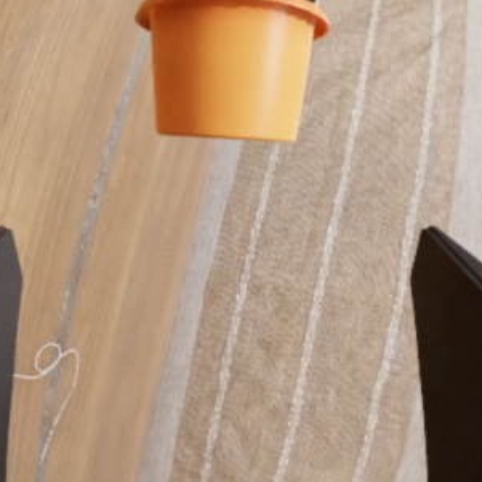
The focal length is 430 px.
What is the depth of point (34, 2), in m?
0.273
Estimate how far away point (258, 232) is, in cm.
61.6
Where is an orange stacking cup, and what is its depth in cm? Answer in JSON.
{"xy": [255, 47], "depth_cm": 10.7}
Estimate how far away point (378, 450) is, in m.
0.487
